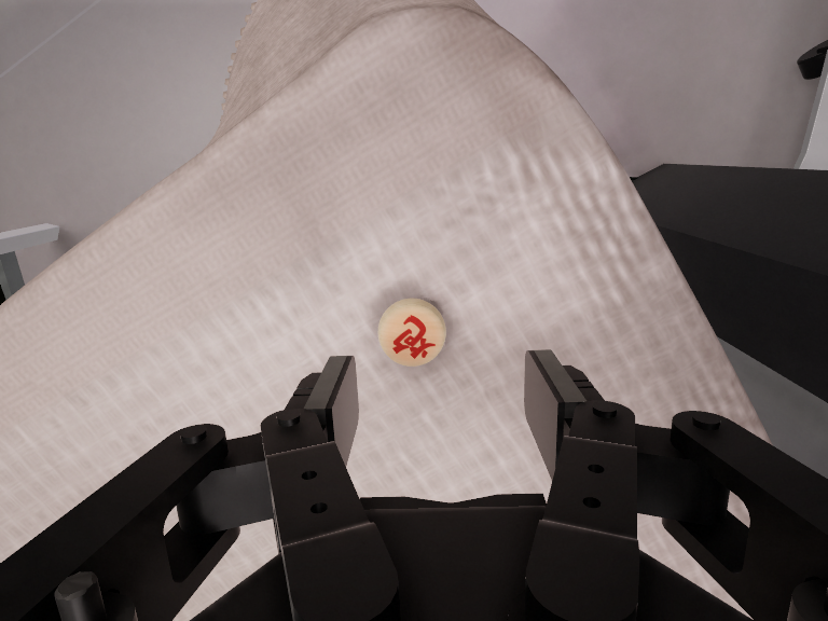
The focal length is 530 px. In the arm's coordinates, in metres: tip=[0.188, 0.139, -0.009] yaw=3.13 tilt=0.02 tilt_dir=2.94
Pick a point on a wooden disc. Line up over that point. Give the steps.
Wooden disc: at (402, 331)
Where the gripper would land: (435, 346)
Offset right in the picture: about -0.011 m
Offset up in the picture: about 0.007 m
Picture right, in the arm's axes = (cos(yaw), sin(yaw)) = (cos(3.13), sin(3.13)) = (-1.000, 0.012)
Picture up, in the arm's axes = (-sin(yaw), cos(yaw)) = (-0.012, -1.000)
Move = offset right * picture right + offset up * picture up = -0.011 * (-1.000, 0.012) + 0.007 * (-0.012, -1.000) = (0.011, -0.007) m
Goal = tip + move = (0.188, 0.139) + (0.011, -0.007) = (0.199, 0.132) m
Distance to move = sqrt(0.011^2 + (-0.007)^2) = 0.013 m
Already lined up (within 0.02 m)? 0.013 < 0.02, so yes
